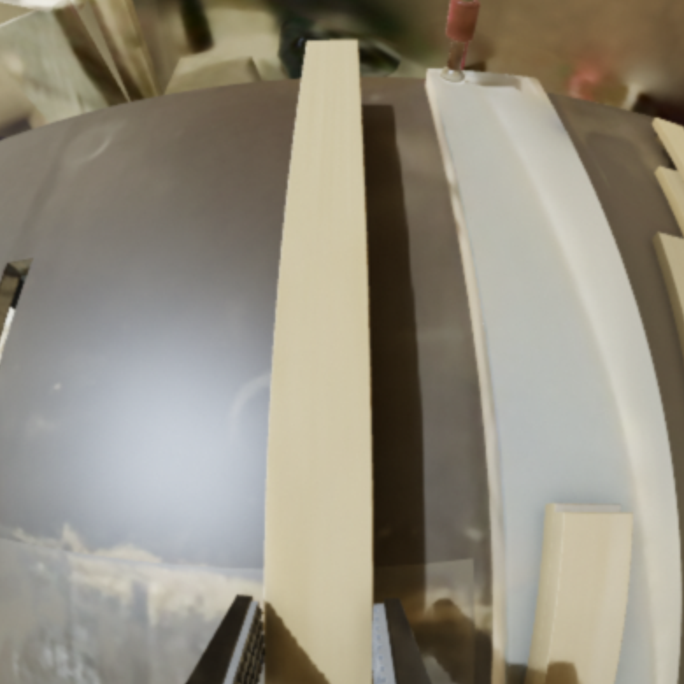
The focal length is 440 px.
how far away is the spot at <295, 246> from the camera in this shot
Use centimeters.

16.5

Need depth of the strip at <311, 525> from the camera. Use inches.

4.8

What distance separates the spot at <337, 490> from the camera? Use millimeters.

128

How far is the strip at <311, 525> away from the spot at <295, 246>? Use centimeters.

10.1

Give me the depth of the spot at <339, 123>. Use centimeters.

19.7

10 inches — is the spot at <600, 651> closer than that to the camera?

yes

